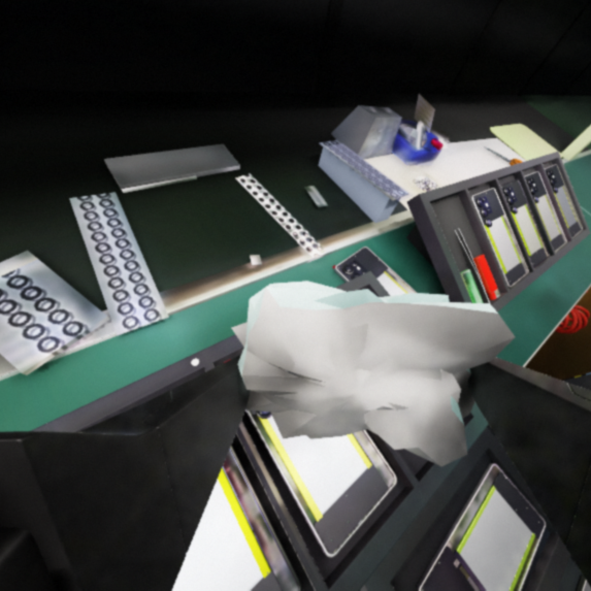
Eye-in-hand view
Q: how much to move the arm left or right and up or down so it lines up with the dark grey tray near (429, 210)
A: right by 128 millimeters, up by 68 millimeters
Q: how much to move the arm left or right and up or down so it lines up with the long ring-patterned strip near (112, 270)
A: left by 247 millimeters, up by 2 millimeters
Q: how much to move the arm left or right and up or down so it lines up with the phone near (496, 518)
A: right by 176 millimeters, down by 265 millimeters
